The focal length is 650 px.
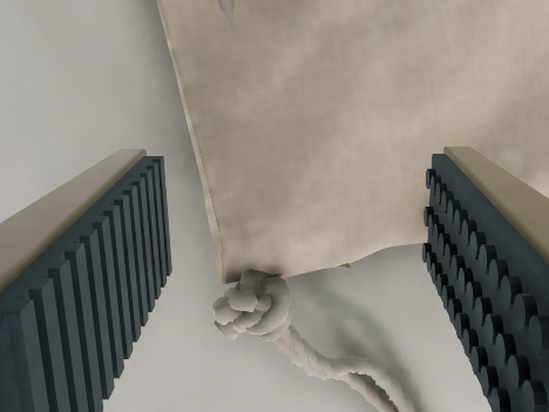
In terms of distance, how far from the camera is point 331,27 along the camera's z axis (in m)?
0.125

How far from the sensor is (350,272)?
0.544 ft

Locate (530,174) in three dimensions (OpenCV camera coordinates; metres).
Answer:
(0.059, -0.007, 0.148)

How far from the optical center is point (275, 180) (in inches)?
4.97

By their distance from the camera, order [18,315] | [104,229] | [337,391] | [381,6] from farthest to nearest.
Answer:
[337,391]
[381,6]
[104,229]
[18,315]

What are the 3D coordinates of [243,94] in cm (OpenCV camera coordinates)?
(-0.6, -2.1, 12.4)

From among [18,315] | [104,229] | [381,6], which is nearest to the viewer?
[18,315]

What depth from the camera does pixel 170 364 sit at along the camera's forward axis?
6.80 inches

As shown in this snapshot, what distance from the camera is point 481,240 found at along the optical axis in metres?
0.069

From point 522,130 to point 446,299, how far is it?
76 millimetres

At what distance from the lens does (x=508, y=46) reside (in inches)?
5.46

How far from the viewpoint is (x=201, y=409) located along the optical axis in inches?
6.98

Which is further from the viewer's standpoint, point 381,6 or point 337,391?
point 337,391

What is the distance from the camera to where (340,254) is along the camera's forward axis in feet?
0.455

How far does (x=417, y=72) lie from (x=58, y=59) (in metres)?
0.079

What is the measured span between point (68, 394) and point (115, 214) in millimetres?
21

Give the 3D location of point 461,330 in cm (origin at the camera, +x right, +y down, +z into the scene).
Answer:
(2.2, 1.5, 7.7)

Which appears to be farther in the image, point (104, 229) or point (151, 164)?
point (151, 164)

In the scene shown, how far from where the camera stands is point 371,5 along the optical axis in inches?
4.96

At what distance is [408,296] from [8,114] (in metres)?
0.106

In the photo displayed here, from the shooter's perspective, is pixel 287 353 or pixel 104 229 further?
pixel 287 353

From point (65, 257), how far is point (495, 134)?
110mm

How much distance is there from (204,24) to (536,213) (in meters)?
0.076
